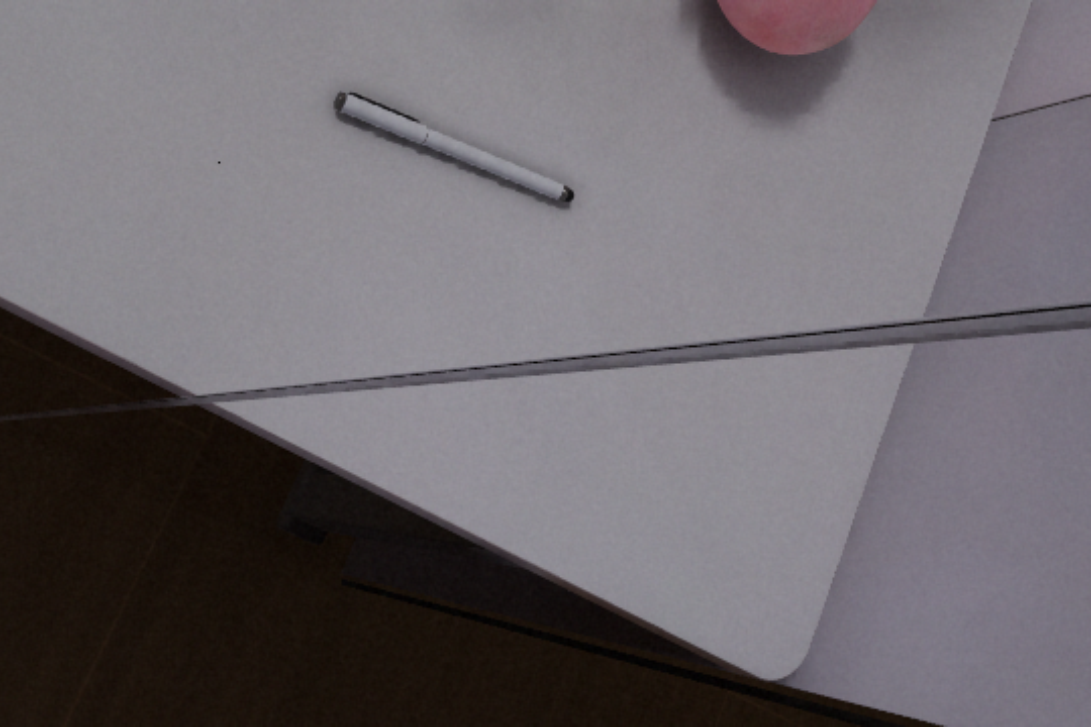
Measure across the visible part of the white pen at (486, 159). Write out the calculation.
Actual size ~ 13.8 cm
Edge pixels: (335, 97), (573, 195)
Size in the image = sqrt((573 - 335)**2 + (195 - 97)**2) = 257 px
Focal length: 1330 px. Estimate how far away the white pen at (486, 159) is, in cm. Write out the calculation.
Depth = focal length * actual size / size in the image = 1330 * 13.8 / 257 = 71.4 cm
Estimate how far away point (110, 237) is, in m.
0.597
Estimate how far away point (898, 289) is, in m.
0.837
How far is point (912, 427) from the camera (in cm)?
80.9
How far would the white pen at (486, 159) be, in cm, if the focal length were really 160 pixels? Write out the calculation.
Depth = focal length * actual size / size in the image = 160 * 13.8 / 257 = 8.6 cm
